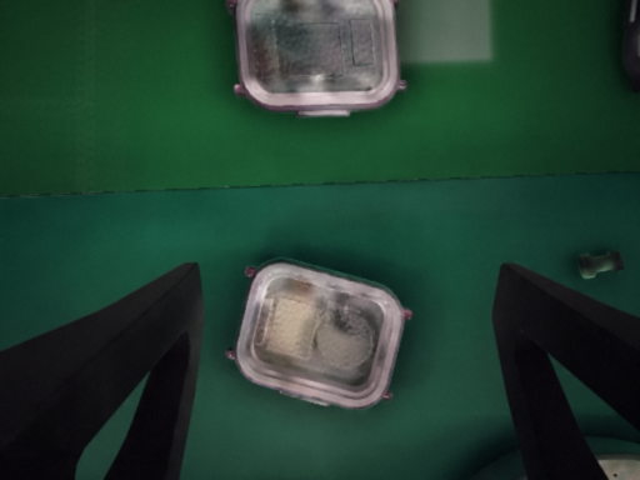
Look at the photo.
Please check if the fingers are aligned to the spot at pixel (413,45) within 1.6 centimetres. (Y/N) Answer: N
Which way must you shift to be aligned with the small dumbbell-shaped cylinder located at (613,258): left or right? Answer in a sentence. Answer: With respect to the fingers, the small dumbbell-shaped cylinder located at (613,258) is located on the right.
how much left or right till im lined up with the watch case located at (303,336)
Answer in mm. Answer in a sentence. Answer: The side offset from the fingertips to the watch case located at (303,336) works out to 11 millimetres left.
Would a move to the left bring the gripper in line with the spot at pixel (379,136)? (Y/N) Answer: N
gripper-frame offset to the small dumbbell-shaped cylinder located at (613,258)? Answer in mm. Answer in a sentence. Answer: Measured from the fingertips in the gripper frame, the small dumbbell-shaped cylinder located at (613,258) lies 81 millimetres right, 26 millimetres down and 50 millimetres forward.
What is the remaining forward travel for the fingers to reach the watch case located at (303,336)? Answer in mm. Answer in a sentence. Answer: Ignoring sideways offset, the watch case located at (303,336) is ahead of the fingertips along the tool axis by 36 millimetres.
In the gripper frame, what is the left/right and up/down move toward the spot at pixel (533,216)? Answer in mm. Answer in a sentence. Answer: In the gripper's own frame, pointing the fingers straight at the spot at pixel (533,216) calls for a shift of 59 millimetres right and 17 millimetres down.
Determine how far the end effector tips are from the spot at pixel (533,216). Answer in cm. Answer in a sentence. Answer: The distance from the fingertips to the spot at pixel (533,216) is 8.6 centimetres.
